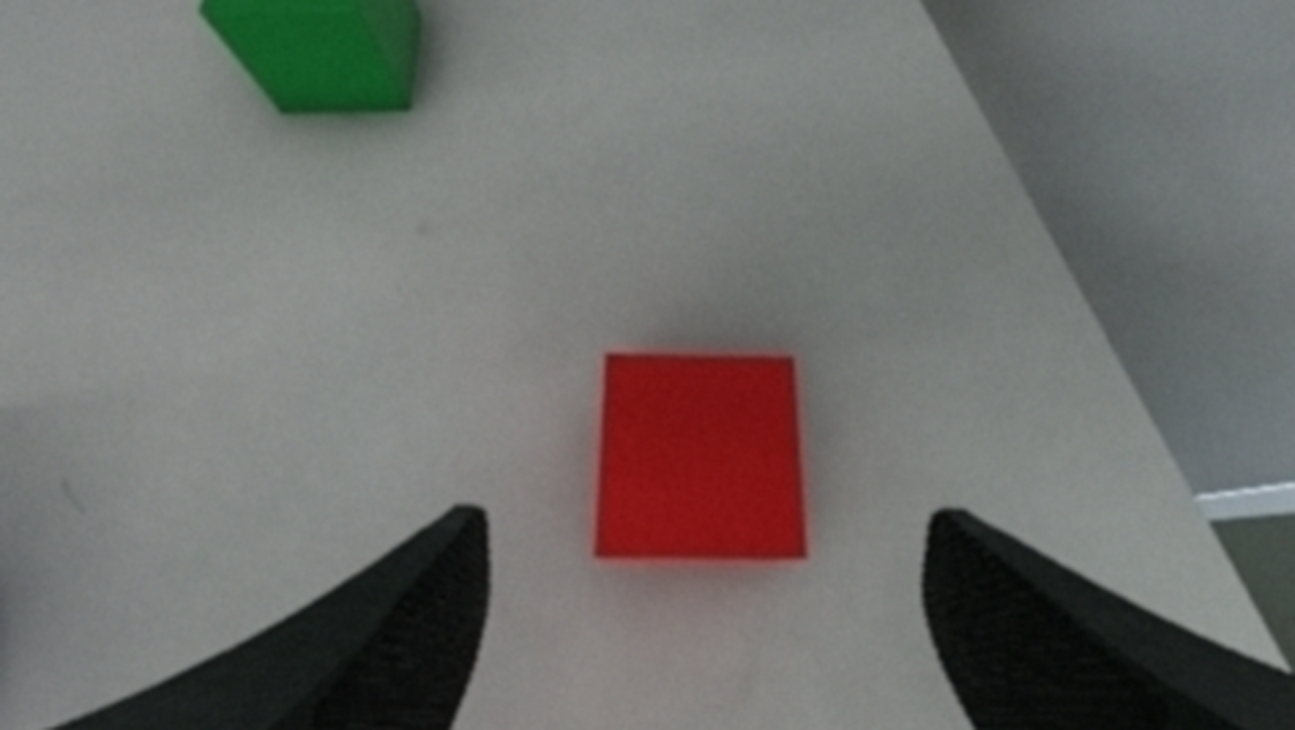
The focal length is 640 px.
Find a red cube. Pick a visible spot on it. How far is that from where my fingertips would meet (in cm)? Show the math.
Where the fingertips would meet: at (710, 570), depth ≈ 10.9 cm
Red cube: at (676, 501), depth ≈ 14.9 cm
Forward = object depth − fingertip depth = 14.9 − 10.9 = 4.0 cm
Right of the fingertips ≈ -0.6 cm
Down from the fingertips ≈ 0.1 cm
Straight-line distance = √(forward² + right² + down²) = √(4.0² + (-0.6)² + 0.1²) = 4.0 cm
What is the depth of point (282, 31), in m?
0.208
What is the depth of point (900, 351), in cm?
21.9
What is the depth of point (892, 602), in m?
0.188
